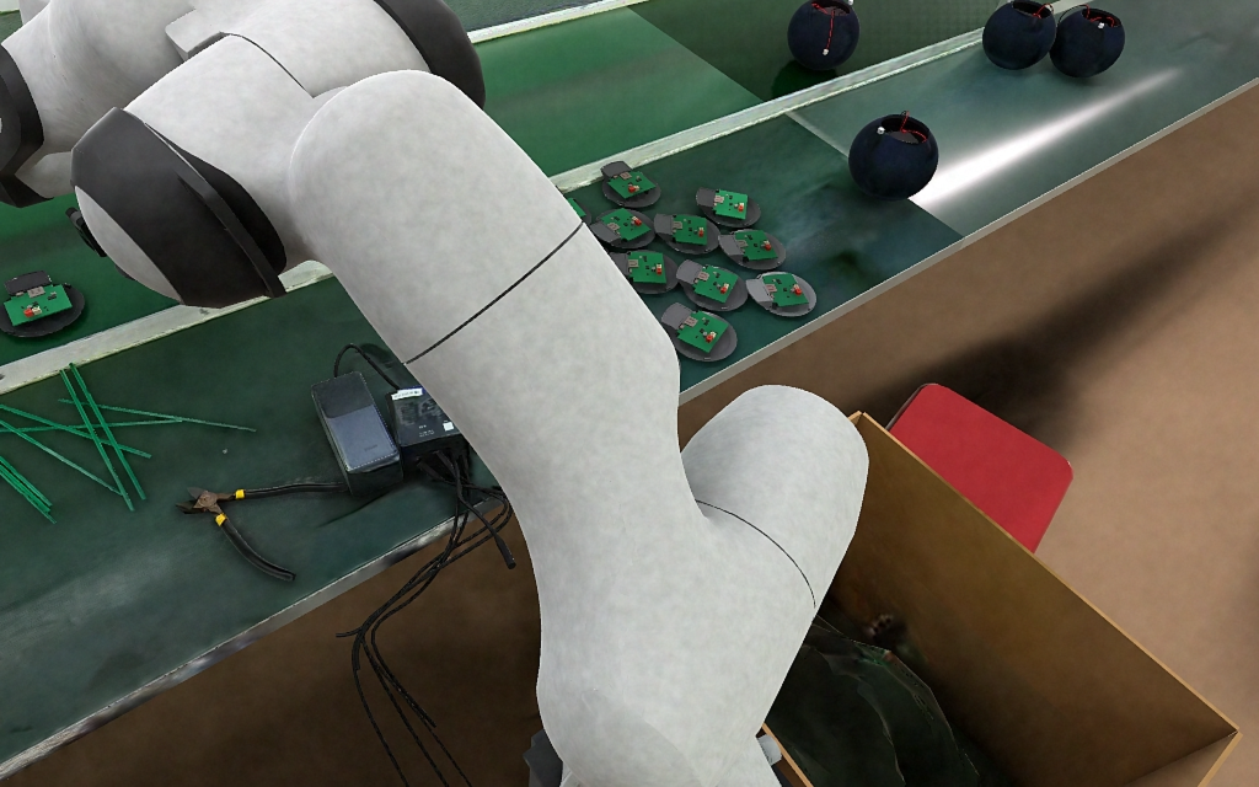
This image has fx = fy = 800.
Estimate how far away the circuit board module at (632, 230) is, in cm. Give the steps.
Physical span: about 8.9 cm
Edges: (595, 221), (655, 236)
Apparent span = sqrt((655 - 595)^2 + (236 - 221)^2) = 62 px
Depth = focal length * physical span / apparent span = 800 * 8.9 / 62 = 114.8 cm
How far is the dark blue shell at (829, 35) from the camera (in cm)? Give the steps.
Physical span: about 13.2 cm
Edges: (786, 35), (859, 35)
Apparent span = 859 - 786 = 73 px
Depth = focal length * physical span / apparent span = 800 * 13.2 / 73 = 144.7 cm
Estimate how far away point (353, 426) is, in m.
0.83
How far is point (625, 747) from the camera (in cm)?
34.3
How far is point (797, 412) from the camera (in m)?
0.45
